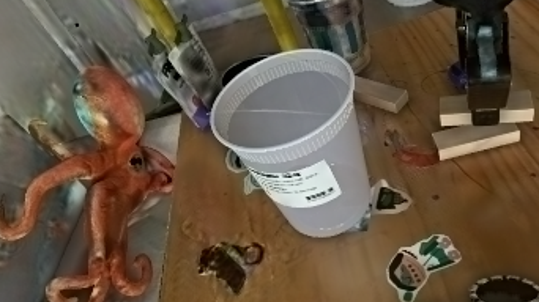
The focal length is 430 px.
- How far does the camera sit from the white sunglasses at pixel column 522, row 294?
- The white sunglasses at pixel column 522, row 294 sits about 290 mm away.
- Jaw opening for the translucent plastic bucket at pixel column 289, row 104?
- 99 mm, roughly.
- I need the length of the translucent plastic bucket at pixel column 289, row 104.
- Roughly 162 mm at its longest.
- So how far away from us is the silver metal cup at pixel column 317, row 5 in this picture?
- Around 469 mm.
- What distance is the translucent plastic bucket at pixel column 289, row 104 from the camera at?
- The camera is 401 mm from the translucent plastic bucket at pixel column 289, row 104.
